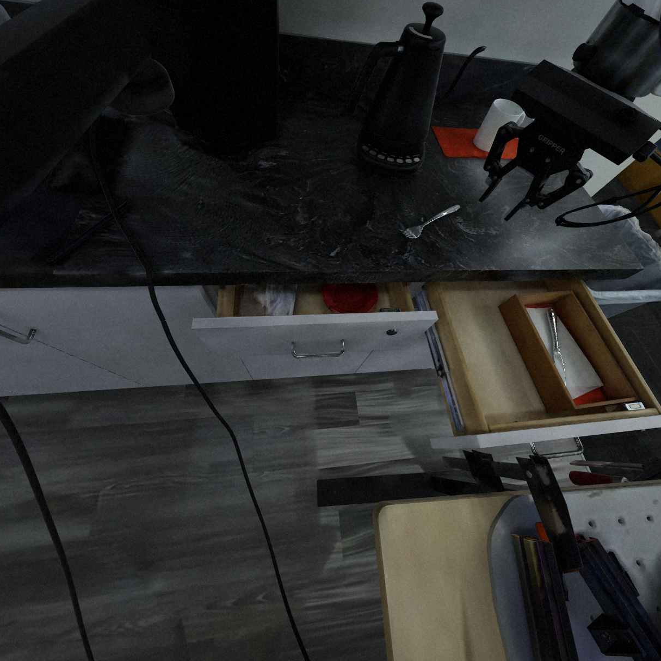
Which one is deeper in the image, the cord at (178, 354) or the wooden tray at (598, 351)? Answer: The wooden tray
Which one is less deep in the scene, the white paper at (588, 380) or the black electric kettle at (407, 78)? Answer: The black electric kettle
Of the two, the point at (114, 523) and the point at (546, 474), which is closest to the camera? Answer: The point at (546, 474)
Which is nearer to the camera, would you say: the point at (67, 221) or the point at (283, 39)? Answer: The point at (67, 221)
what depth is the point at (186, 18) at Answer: 391 mm
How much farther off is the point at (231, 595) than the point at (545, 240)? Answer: 347 mm
